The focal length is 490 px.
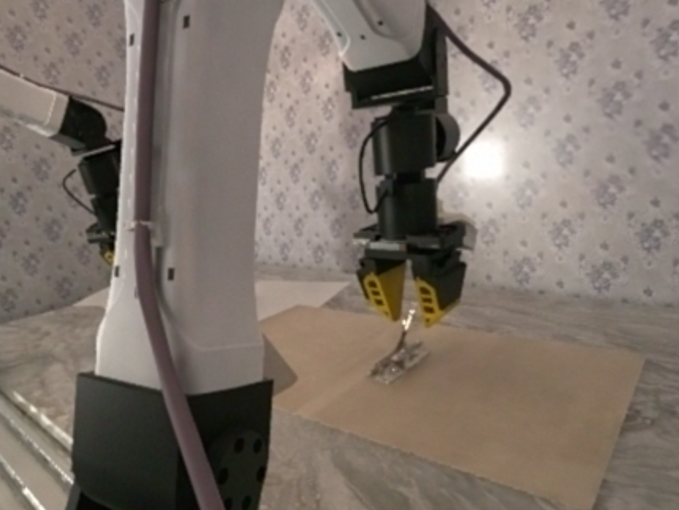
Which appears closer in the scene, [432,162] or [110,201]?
[432,162]

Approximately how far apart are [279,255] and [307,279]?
0.737 feet

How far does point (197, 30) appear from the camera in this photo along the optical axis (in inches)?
7.60

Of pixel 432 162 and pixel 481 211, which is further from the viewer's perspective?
pixel 481 211

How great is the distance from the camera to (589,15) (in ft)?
2.556

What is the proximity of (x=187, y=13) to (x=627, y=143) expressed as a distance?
2.436 ft

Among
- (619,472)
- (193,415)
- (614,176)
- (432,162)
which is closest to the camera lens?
(193,415)

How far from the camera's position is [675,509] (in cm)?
34.7

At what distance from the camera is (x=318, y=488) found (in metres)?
0.365

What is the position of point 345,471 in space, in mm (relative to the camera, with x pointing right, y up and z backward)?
(-1, -175, -387)

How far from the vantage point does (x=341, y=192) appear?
3.620 ft

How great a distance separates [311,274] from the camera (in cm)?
110.8

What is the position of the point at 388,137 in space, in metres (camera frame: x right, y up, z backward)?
(0.035, 0.102, -0.450)

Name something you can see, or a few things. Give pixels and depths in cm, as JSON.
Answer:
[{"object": "brown rectangular board", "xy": [573, 395], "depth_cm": 50.2}]

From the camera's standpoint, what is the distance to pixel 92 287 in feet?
3.465

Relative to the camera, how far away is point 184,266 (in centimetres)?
18.6

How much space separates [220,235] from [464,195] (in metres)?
0.783

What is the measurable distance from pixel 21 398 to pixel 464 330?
58.0 cm
